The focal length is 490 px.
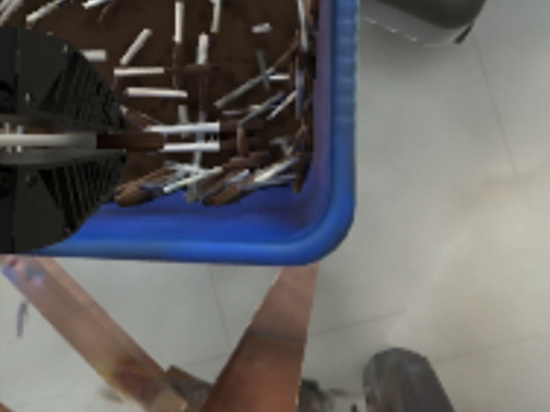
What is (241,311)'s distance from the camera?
980 mm

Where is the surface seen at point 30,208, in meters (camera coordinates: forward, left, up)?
(0.128, 0.063, 0.001)

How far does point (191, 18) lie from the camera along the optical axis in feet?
0.887

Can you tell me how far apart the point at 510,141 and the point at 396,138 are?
8.12 inches

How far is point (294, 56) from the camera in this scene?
0.879ft

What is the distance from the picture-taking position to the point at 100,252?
0.232 m

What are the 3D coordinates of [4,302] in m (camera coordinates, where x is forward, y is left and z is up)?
(1.039, 0.547, -0.183)

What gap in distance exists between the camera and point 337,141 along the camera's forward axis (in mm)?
212

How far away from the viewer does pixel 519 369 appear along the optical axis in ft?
3.047

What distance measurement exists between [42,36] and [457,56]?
0.895m

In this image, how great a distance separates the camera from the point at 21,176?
123 mm

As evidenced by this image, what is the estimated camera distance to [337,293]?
0.954 metres

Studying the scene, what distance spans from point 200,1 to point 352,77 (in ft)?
0.375

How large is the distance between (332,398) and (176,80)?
842 millimetres

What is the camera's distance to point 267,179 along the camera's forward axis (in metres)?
0.277

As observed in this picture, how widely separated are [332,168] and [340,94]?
32mm

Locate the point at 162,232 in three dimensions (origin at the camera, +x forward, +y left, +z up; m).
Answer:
(0.237, 0.053, -0.010)
